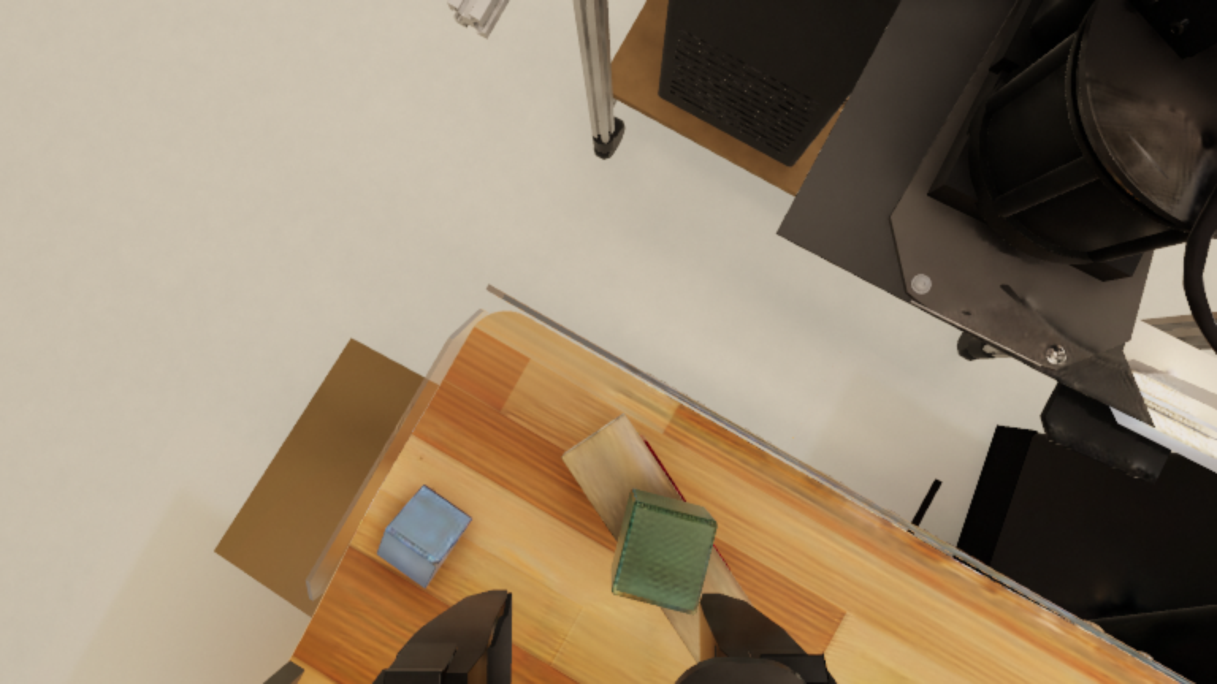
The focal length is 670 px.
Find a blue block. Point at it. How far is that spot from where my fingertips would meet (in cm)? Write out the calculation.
Where the fingertips would meet: at (605, 631), depth: about 16.6 cm
Blue block: at (425, 534), depth: about 30.3 cm
Ahead = object depth - fingertip depth = 30.3 - 16.6 = 13.7 cm
Right of the fingertips: about -8.2 cm
Down from the fingertips: about 1.5 cm
Distance = sqrt(ahead^2 + right^2 + down^2) = sqrt(13.7^2 + (-8.2)^2 + 1.5^2) = 16.0 cm
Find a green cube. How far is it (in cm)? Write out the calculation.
Pixel: (656, 553)
Edge pixels: (650, 604), (676, 498)
Size in pixels = sqrt((676 - 650)^2 + (604 - 498)^2) = 109 px
Real size: about 3.7 cm
Depth = focal length * real size / size in pixels = 670 * 3.7 / 109 = 22.7 cm
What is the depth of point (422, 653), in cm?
12.6
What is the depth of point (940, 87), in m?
0.305
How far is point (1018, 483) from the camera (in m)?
0.760
